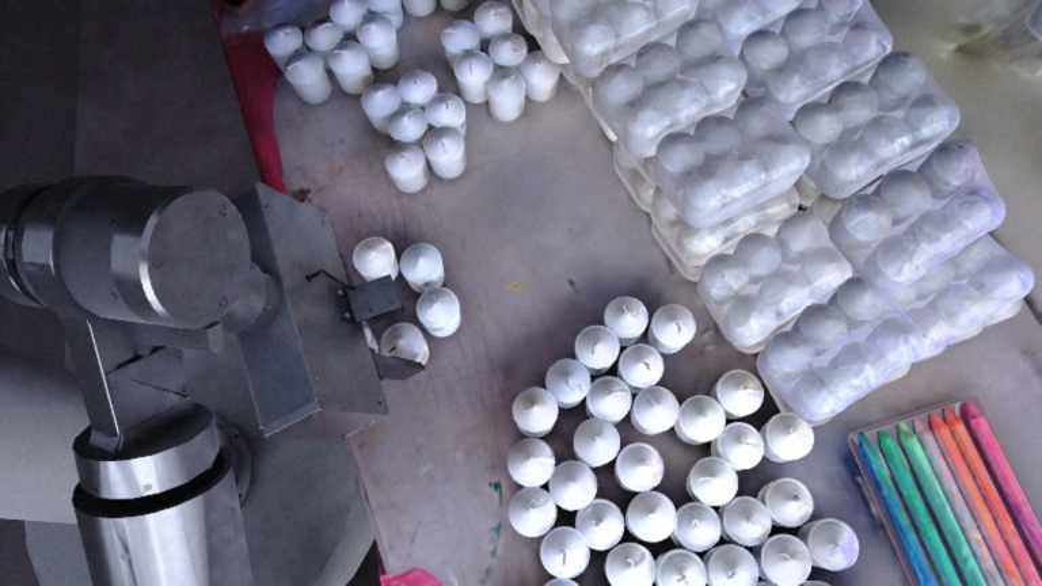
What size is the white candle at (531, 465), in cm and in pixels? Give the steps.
True size ~ 3.8 cm
Endpoints: (531, 438), (531, 486)
Size in the image = 486 - 438 = 48 px
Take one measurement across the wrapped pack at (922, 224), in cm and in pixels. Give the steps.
True size ~ 7.7 cm
Endpoints: (889, 172), (945, 259)
Size in the image = sqrt((945 - 889)**2 + (259 - 172)**2) = 103 px
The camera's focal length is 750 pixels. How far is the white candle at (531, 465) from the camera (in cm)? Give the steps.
Depth = focal length * true size / size in the image = 750 * 3.8 / 48 = 59.4 cm
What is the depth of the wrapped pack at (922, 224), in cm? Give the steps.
Depth = focal length * true size / size in the image = 750 * 7.7 / 103 = 56.1 cm
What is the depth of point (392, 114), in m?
0.723
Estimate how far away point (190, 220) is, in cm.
30.7
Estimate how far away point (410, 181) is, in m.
0.711
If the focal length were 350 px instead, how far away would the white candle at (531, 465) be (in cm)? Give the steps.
Depth = focal length * true size / size in the image = 350 * 3.8 / 48 = 27.7 cm
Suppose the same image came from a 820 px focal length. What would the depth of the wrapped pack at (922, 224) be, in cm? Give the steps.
Depth = focal length * true size / size in the image = 820 * 7.7 / 103 = 61.3 cm
